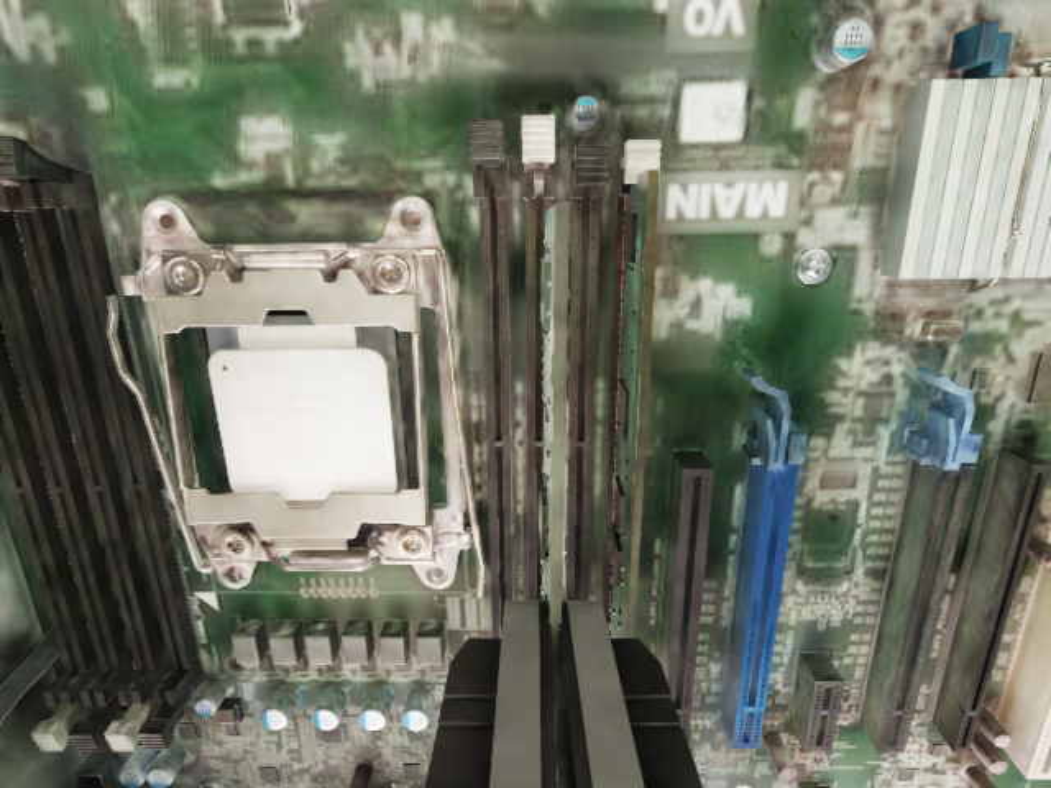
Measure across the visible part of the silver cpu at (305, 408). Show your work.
Real span ≈ 4.4 cm
Endpoints: (216, 416), (402, 401)
Apparent span = √((402 - 216)² + (416 - 401)²) = 187 px
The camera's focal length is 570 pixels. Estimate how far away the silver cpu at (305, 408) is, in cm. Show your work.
Depth = focal length × real span / apparent span = 570 × 4.4 / 187 = 13.4 cm
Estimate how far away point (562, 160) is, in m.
0.127
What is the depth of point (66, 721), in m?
0.159
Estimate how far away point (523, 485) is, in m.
0.150
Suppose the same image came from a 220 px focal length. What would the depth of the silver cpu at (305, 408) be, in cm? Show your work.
Depth = focal length × real span / apparent span = 220 × 4.4 / 187 = 5.2 cm
